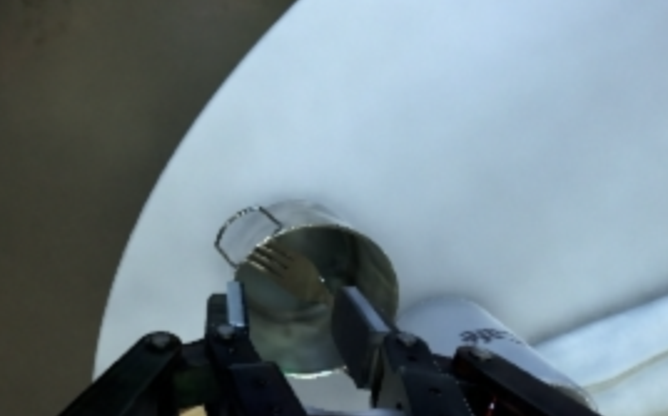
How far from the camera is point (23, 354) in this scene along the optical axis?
93.9 centimetres

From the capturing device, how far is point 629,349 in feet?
1.126

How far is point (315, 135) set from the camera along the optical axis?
281 millimetres

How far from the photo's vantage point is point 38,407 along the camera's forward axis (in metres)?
0.983

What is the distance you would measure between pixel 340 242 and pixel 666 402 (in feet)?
0.842

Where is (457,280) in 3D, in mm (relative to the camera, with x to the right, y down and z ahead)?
(79, 55, 334)

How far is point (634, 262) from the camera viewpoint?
36.5cm

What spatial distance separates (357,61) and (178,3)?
76.7cm

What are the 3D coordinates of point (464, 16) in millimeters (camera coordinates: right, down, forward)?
(64, -104, 289)

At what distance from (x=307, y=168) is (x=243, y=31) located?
0.753m

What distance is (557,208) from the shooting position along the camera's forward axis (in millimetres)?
338

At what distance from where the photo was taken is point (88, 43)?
84.2cm

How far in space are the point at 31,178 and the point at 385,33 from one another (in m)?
0.931

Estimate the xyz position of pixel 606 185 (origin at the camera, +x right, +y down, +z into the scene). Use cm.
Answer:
(16.5, -0.9, 34.2)

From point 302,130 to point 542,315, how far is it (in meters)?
0.227

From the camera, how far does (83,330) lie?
971mm

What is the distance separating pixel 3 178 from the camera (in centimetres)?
83.9
